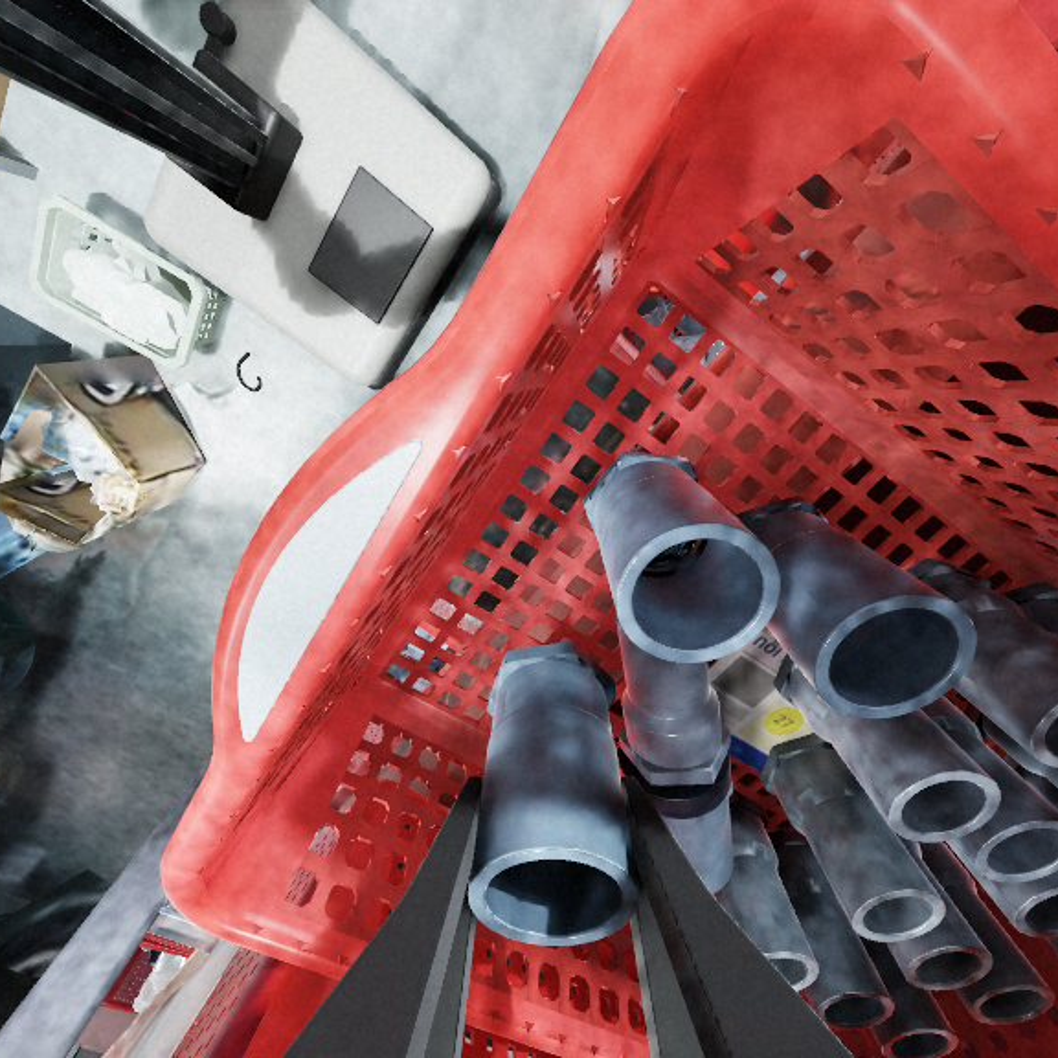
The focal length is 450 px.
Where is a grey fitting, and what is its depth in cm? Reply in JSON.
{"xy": [665, 559], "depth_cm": 13.5}
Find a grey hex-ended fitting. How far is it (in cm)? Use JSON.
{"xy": [548, 812], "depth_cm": 8.7}
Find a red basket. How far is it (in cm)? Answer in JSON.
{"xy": [427, 454], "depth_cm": 6.2}
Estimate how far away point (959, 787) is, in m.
0.123
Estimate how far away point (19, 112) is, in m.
0.888
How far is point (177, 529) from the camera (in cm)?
124.7
